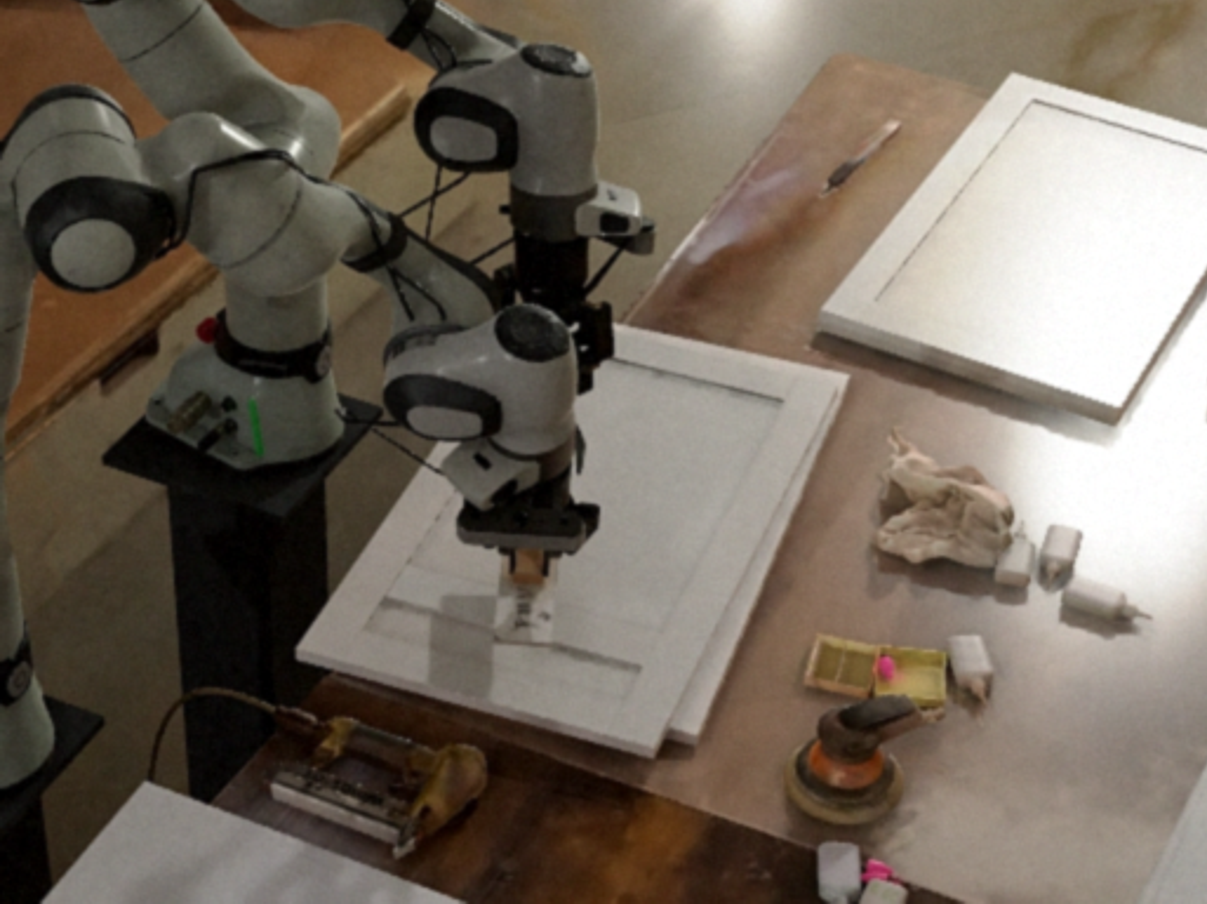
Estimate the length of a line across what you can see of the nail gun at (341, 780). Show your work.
Actual span ≈ 19.6 cm
Edge pixels: (273, 765), (461, 808)
Span in pixels = √((461 − 273)² + (808 − 765)²) = 193 px
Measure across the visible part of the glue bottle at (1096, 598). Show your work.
Actual span ≈ 6.7 cm
Edge pixels: (1065, 587), (1124, 608)
Span in pixels = √((1124 − 1065)² + (608 − 587)²) = 63 px
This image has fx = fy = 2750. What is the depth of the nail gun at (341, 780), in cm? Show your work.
Depth = focal length × actual span / span in pixels = 2750 × 19.6 / 193 = 279.3 cm
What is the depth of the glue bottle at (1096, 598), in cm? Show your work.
Depth = focal length × actual span / span in pixels = 2750 × 6.7 / 63 = 292.5 cm
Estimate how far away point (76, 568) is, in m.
4.199
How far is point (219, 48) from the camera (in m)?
2.817
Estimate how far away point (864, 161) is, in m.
3.689
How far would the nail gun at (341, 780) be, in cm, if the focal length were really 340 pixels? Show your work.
Depth = focal length × actual span / span in pixels = 340 × 19.6 / 193 = 34.5 cm
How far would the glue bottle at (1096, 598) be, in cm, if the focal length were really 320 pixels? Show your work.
Depth = focal length × actual span / span in pixels = 320 × 6.7 / 63 = 34.0 cm
